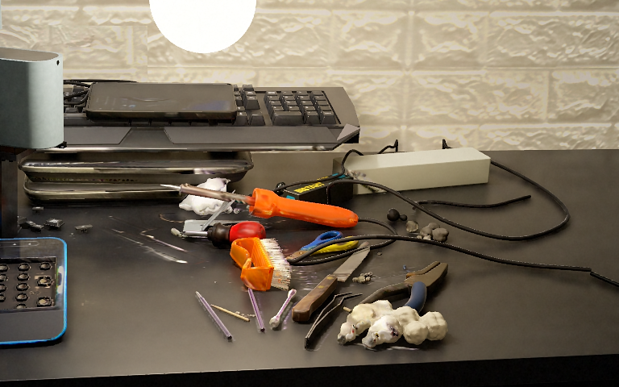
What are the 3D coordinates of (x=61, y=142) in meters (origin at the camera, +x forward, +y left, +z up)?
(1.036, 0.232, 0.048)

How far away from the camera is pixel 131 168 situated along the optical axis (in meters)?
1.22

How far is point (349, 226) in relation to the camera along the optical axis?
1188 millimetres

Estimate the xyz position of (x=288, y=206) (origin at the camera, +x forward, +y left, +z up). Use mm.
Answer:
(1161, 22, -14)

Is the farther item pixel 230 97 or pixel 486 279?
pixel 230 97

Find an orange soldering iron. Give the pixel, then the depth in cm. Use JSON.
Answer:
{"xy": [330, 214], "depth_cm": 117.3}

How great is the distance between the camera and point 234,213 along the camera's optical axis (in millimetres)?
1221

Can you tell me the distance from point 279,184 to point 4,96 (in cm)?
37.4

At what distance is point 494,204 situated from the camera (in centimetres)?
127.0

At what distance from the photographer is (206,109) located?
1246 millimetres

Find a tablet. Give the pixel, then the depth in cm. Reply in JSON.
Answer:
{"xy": [198, 108], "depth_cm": 124.7}

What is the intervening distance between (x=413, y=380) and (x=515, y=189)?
1.587ft

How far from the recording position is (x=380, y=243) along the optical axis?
115.0 cm

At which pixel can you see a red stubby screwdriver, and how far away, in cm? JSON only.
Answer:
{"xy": [220, 231], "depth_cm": 111.1}

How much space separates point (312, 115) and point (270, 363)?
443 millimetres

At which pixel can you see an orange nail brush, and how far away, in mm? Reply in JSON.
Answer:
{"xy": [275, 270], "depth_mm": 1035}

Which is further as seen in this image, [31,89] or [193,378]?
[31,89]

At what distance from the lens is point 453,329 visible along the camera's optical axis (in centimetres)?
96.5

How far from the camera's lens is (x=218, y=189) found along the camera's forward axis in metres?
1.22

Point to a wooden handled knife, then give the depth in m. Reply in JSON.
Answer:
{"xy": [324, 286], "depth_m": 1.011}

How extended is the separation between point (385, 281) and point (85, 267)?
28.8 centimetres

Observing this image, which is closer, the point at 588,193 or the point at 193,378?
the point at 193,378
